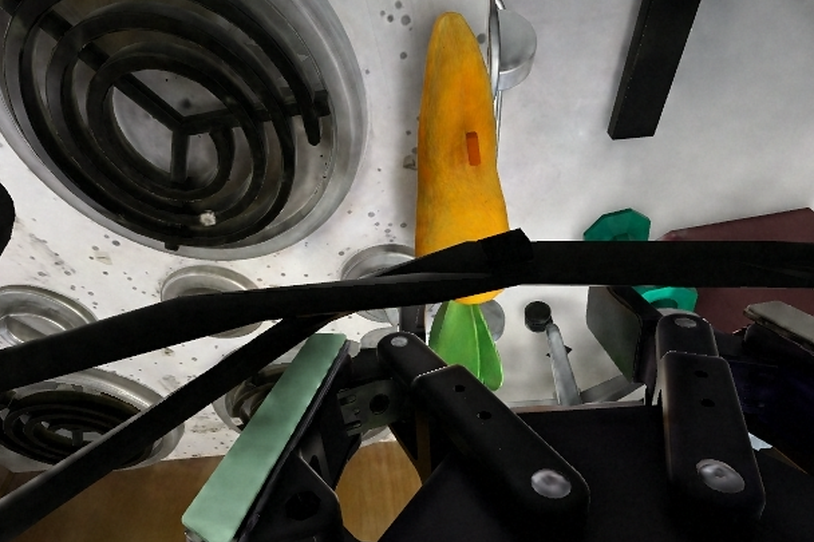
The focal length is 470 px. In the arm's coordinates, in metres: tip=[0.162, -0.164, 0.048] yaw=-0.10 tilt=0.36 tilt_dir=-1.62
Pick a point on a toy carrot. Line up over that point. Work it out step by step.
Toy carrot: pixel (458, 170)
Spot straight below the gripper: (489, 252)
Error right in the image ≈ -0.012 m
Error up in the image ≈ 0.033 m
Image right, in the arm's axes = (cos(yaw), sin(yaw)) = (cos(-0.10), sin(-0.10)) = (0.995, -0.100)
Image up, in the arm's axes = (-sin(yaw), cos(yaw)) = (0.100, 0.995)
Move = error right * image right + error up * image up = -0.012 * (0.995, -0.100) + 0.033 * (0.100, 0.995) = (-0.009, 0.034) m
Target = tip + move = (0.162, -0.164) + (-0.009, 0.034) = (0.153, -0.130) m
Distance to move = sqrt((-0.009)^2 + 0.034^2) = 0.035 m
Lined up before the move (within 0.02 m)? 0.035 >= 0.02, so no
